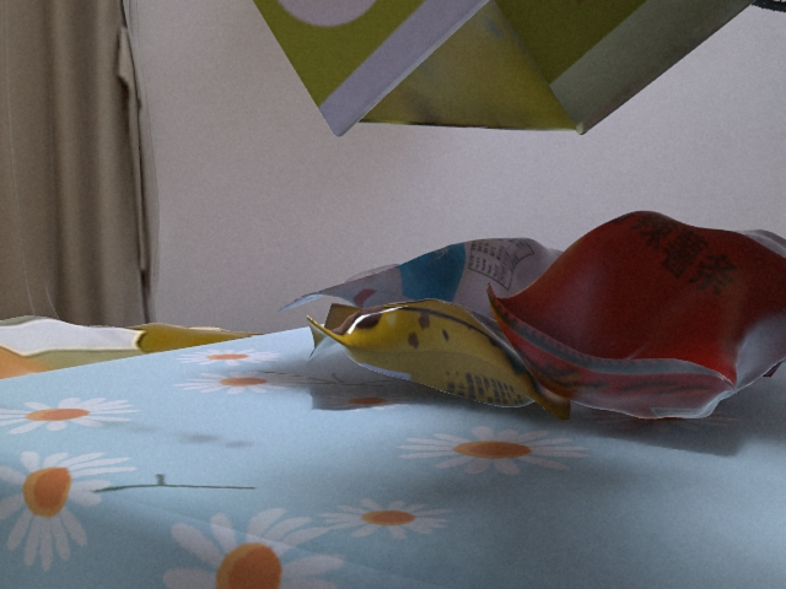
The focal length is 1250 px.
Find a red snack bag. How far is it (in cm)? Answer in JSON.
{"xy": [628, 341], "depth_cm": 47.1}
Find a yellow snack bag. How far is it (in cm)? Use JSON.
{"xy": [424, 331], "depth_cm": 51.7}
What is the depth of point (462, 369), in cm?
51.3
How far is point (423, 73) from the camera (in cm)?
62.5
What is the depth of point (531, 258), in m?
0.615
